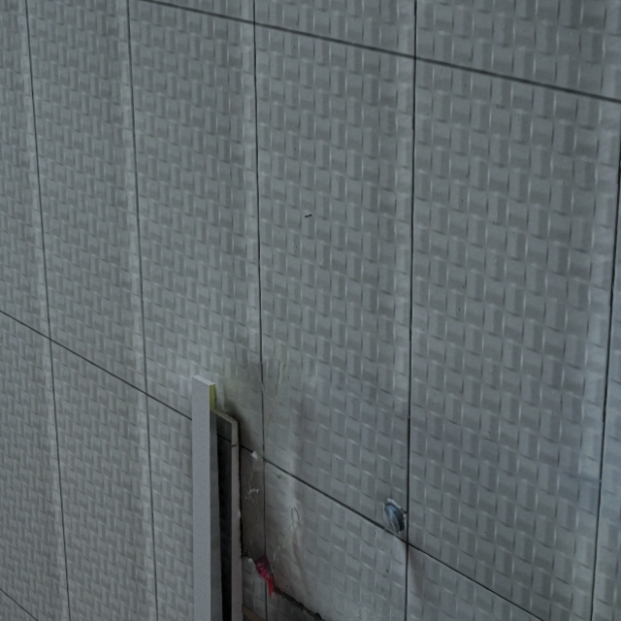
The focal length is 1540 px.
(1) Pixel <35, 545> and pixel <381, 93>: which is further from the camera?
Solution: pixel <35, 545>
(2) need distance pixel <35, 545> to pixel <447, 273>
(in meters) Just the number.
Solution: 1.58
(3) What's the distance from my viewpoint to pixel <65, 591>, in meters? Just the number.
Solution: 3.23
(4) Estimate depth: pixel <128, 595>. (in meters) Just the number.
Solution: 3.00
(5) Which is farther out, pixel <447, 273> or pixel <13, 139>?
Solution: pixel <13, 139>
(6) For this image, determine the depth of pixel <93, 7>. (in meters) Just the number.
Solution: 2.62
